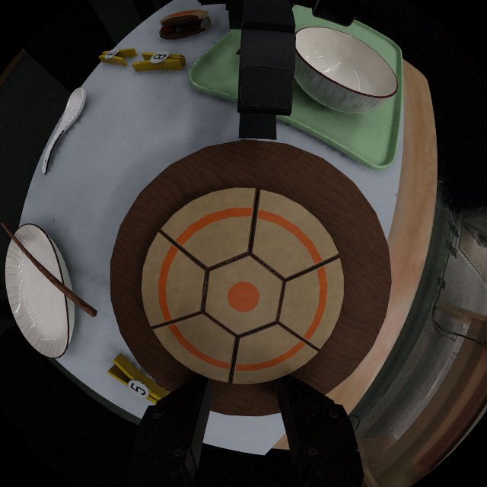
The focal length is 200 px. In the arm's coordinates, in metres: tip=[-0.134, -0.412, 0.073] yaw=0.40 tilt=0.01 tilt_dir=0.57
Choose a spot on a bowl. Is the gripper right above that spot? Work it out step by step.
Bowl: at (326, 53)
Going straight down, the gripper lands at: (244, 348)
Offset right in the picture ~ 0.101 m
Offset up in the picture ~ 0.334 m
Picture right, in the arm's axes = (cos(yaw), sin(yaw)) = (cos(0.40), sin(0.40)) = (0.921, 0.389)
Picture up, in the arm's axes = (-sin(yaw), cos(yaw)) = (-0.389, 0.921)
Move = offset right * picture right + offset up * picture up = 0.101 * (0.921, 0.389) + 0.334 * (-0.389, 0.921) = (-0.037, 0.347) m
Goal = tip + move = (-0.134, -0.412) + (-0.037, 0.347) = (-0.171, -0.065) m
Length of the move = sqrt((-0.037)**2 + 0.347**2) = 0.349 m
Lined up (within 0.02 m)? 0.349 >= 0.02, so no
